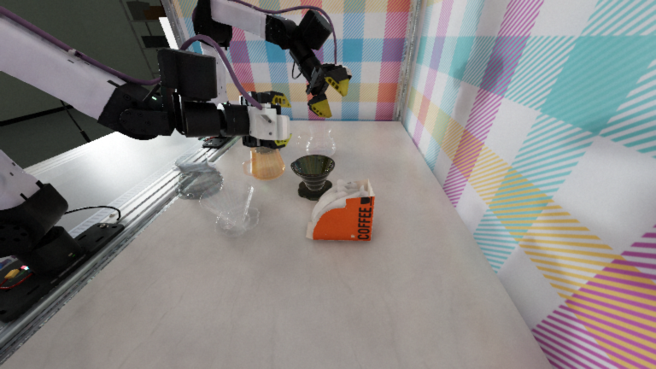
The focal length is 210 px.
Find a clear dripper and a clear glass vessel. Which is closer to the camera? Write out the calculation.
Clear dripper: pixel (240, 193), depth ≈ 48.3 cm
Clear glass vessel: pixel (319, 137), depth ≈ 70.0 cm
Depths: 48.3 < 70.0
Closer to the camera: clear dripper
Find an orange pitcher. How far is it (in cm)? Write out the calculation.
Location: (272, 165)
Edges: (242, 164), (285, 164)
Size in pixels = 285 − 242 = 43 px
Real size ≈ 12.1 cm
Depth = focal length × real size ÷ size in pixels = 210 × 12.1 ÷ 43 = 59.1 cm
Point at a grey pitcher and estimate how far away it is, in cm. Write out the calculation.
Location: (204, 174)
Edges: (174, 188), (209, 165)
Size in pixels = √((209 − 174)² + (188 − 165)²) = 42 px
Real size ≈ 9.8 cm
Depth = focal length × real size ÷ size in pixels = 210 × 9.8 ÷ 42 = 49.0 cm
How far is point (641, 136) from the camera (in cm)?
19.5
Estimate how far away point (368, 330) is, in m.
0.30
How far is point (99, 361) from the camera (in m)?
0.28
